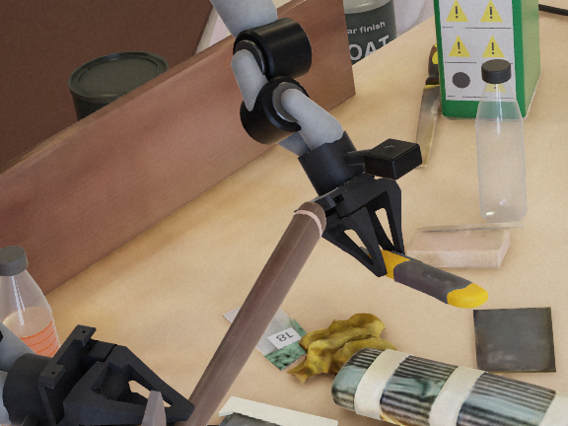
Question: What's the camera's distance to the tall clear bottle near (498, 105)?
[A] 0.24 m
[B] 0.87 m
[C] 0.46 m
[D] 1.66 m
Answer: [D] 1.66 m

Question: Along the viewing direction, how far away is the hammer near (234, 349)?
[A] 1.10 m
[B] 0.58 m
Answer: [A] 1.10 m

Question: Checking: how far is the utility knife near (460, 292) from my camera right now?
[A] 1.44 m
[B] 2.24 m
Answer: [A] 1.44 m

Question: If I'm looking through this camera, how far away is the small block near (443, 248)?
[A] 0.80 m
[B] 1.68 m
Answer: [B] 1.68 m

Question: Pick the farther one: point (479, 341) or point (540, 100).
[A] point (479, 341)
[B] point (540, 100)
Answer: [B] point (540, 100)

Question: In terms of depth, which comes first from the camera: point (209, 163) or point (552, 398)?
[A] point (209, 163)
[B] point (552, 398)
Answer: [B] point (552, 398)

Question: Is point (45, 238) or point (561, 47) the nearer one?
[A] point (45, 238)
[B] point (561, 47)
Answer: [A] point (45, 238)

